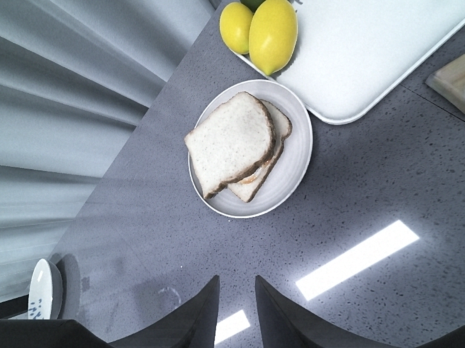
the bread slice at (x=223, y=135) side relative to gripper (left/right): left
remaining stroke from fingertips to the bread slice at (x=223, y=135) (mm): 169
left or right from the fingertips to the spot at (x=421, y=212): right
the yellow lemon at (x=266, y=22) horizontal side vs hand: right
vertical aim offset for the bread slice at (x=223, y=135), gripper frame (mm): 54 up
hand move to the spot at (x=223, y=31) (mm): 16 left, 188 up, 253 forward
distance from fingertips to the spot at (x=158, y=280) (mm): 311
